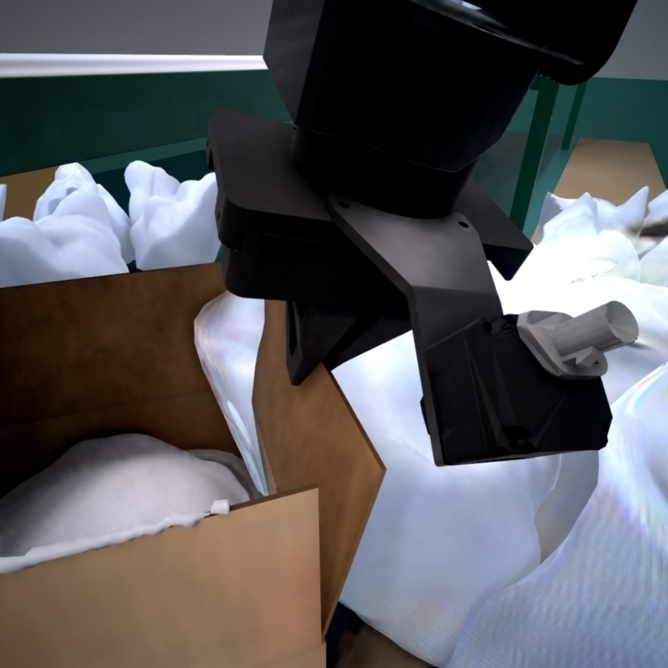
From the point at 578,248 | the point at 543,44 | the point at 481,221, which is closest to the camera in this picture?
the point at 543,44

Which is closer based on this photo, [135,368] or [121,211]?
[135,368]

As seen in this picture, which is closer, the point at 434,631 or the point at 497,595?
the point at 497,595

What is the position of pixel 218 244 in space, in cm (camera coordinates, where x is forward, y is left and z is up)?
(88.2, 22.3, 17.2)

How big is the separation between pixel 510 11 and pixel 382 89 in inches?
1.76

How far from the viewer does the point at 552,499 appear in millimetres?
334

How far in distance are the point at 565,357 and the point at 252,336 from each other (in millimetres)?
219

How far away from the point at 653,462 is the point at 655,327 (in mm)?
182

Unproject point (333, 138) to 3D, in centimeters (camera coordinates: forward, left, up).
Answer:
(12.3, 0.0, 5.3)

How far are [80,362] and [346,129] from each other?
23.3 cm

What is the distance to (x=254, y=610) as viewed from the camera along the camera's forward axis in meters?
0.150

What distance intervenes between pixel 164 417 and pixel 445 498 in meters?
0.189

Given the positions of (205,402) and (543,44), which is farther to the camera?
(205,402)

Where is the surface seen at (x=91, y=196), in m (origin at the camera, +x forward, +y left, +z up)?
(0.710, 0.377, 0.213)

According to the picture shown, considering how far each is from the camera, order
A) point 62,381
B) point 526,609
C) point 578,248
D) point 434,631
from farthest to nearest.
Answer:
point 578,248 > point 434,631 > point 62,381 > point 526,609

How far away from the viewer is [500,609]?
258 mm

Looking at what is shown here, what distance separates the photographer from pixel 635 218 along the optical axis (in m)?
0.806

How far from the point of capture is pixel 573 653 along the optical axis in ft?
0.707

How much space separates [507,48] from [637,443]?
209mm

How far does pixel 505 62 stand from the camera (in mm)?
100

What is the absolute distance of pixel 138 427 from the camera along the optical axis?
307 millimetres

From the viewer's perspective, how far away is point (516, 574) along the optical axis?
293mm

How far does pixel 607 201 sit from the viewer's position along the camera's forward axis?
0.811 meters
